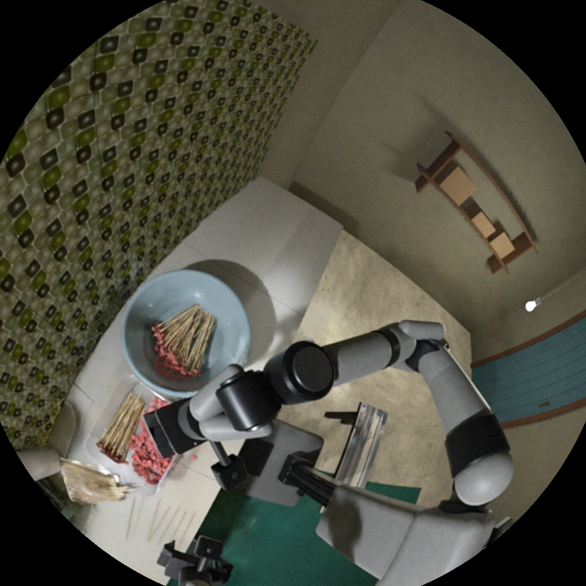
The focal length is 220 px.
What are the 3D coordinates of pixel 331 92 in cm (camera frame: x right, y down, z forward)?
(26.7, -138.6, 106.0)

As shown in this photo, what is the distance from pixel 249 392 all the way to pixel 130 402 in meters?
0.485

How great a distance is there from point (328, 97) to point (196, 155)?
1280 mm

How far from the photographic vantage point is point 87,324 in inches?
15.05

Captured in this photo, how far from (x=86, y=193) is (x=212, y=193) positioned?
0.528 meters

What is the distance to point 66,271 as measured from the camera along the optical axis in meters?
0.259

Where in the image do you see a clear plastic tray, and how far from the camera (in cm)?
(125, 475), 29.0 cm

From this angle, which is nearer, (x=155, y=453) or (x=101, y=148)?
(x=101, y=148)

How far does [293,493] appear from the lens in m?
0.827

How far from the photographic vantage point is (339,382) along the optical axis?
23.6 centimetres

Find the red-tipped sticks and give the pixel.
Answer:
(171,356)

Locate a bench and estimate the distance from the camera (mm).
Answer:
(347, 471), 825 mm

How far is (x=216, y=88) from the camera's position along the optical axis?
0.337 metres

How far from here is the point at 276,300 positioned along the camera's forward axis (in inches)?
29.65

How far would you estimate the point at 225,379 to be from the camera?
0.681ft

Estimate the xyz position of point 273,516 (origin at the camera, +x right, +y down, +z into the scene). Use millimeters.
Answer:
(-118, 1373, 851)

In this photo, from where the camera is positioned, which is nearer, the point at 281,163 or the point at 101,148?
the point at 101,148

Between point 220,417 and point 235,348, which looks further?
point 235,348

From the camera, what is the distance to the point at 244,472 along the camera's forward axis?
226mm

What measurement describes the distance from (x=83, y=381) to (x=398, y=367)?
2.612 feet
